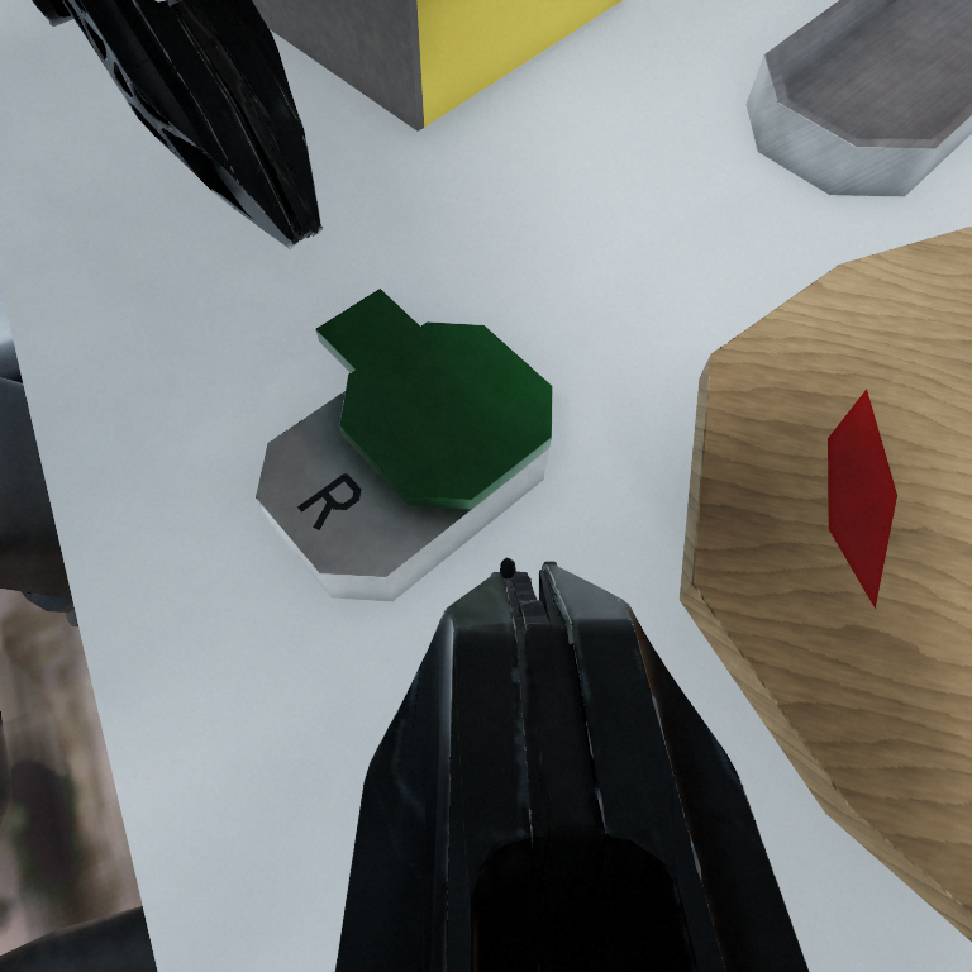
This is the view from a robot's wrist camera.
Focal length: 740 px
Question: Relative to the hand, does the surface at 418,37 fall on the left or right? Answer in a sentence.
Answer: From the hand's current position, the surface at 418,37 is to the left.

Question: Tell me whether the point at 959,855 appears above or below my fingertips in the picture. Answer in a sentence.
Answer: In the picture, the point at 959,855 is below the fingertips.

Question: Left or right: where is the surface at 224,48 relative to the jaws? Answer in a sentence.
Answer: For alignment with the surface at 224,48, the direction of travel is left.

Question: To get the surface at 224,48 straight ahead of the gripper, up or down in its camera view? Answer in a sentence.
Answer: Seen from the hand camera, aiming at the surface at 224,48 calls for a shift up.

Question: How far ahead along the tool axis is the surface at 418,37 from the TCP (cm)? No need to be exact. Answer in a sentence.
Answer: Projected onto the approach axis, the distance from the fingertips to the surface at 418,37 comes to 17 cm.

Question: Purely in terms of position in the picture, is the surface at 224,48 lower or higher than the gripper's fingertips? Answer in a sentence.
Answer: In the picture, the surface at 224,48 appears higher than the gripper's fingertips.

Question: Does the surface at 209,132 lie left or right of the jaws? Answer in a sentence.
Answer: The lateral correction needed for the surface at 209,132 is to the left.

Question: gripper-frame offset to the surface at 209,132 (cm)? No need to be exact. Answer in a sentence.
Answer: Move the gripper 7 cm to the left, 5 cm up and 9 cm forward.

